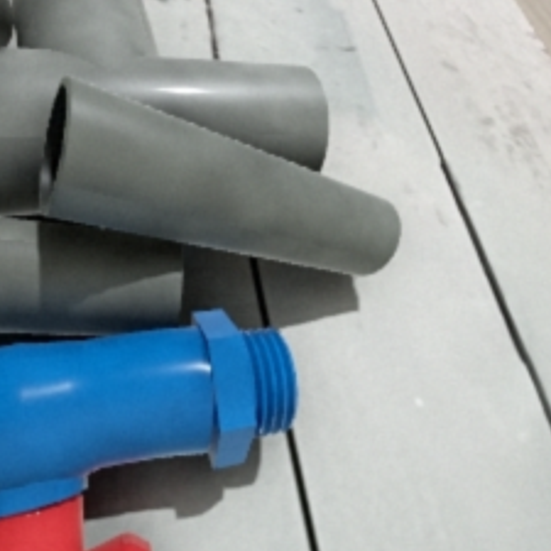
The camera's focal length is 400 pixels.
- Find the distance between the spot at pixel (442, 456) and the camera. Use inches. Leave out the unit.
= 4
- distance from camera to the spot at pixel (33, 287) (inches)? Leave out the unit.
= 3
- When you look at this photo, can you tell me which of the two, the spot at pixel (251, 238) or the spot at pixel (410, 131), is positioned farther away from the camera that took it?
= spot at pixel (410, 131)
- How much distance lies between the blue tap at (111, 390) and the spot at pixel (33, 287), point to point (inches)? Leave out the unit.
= 1
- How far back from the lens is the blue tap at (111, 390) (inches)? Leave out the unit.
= 2
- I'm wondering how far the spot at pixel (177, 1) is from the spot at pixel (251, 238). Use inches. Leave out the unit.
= 5
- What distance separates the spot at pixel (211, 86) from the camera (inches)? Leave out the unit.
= 3
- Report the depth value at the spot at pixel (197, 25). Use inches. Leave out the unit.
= 6
